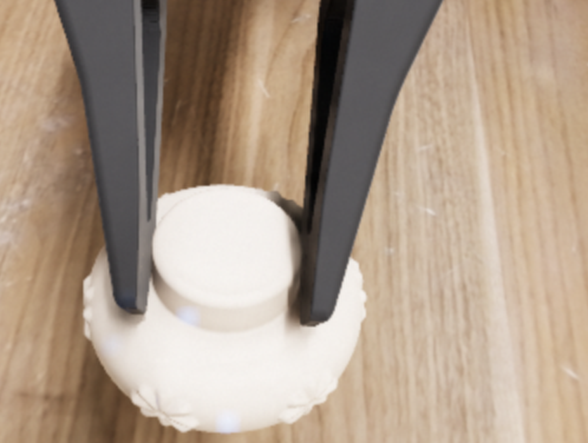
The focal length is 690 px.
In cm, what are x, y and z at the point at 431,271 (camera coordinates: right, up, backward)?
(5.5, -2.2, -29.4)

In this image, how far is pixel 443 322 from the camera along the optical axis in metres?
0.278

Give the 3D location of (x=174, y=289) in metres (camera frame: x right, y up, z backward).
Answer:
(-0.020, -0.011, -0.111)

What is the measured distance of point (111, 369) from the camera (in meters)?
0.115

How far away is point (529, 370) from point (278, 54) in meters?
0.205

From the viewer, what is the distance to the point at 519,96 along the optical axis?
0.376 meters

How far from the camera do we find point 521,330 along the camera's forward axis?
280mm

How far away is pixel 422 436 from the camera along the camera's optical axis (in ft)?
0.800

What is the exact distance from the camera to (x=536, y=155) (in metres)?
0.348

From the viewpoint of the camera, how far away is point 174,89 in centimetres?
35.4

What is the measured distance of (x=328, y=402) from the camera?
24.8 cm

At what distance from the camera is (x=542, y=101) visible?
375mm

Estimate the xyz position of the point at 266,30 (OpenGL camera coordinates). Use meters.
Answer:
(-0.017, 0.100, -0.393)
